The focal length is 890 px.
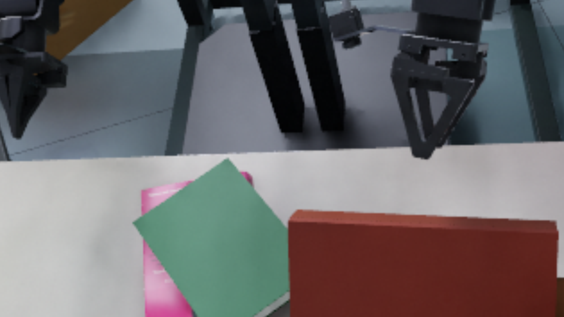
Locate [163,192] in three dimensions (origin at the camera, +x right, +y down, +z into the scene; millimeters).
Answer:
(-177, 51, 1325)

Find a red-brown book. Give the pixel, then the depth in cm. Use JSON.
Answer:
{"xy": [357, 276], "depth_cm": 79.1}

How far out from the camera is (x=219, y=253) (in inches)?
48.04

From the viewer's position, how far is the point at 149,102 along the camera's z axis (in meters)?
2.449

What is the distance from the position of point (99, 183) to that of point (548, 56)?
4.454ft

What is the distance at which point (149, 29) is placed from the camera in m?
2.600

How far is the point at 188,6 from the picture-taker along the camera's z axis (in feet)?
7.689

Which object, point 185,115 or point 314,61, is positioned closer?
point 314,61

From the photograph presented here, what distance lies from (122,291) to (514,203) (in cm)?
57.2

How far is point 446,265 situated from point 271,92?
3.804 ft

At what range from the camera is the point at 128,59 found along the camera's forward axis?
8.367ft

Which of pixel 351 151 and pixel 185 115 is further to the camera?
pixel 185 115

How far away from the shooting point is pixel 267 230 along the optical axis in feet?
4.024

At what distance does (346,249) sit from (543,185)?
558 mm

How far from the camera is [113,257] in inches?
51.79

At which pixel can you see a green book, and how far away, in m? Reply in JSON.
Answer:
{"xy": [235, 260], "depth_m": 1.210}

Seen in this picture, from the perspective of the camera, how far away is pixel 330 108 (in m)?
1.925

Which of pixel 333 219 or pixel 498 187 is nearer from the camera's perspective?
pixel 333 219

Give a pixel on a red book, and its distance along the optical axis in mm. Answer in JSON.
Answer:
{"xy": [393, 215], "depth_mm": 804}

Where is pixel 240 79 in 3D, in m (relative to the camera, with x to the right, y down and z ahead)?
(-0.099, -0.189, 2.128)
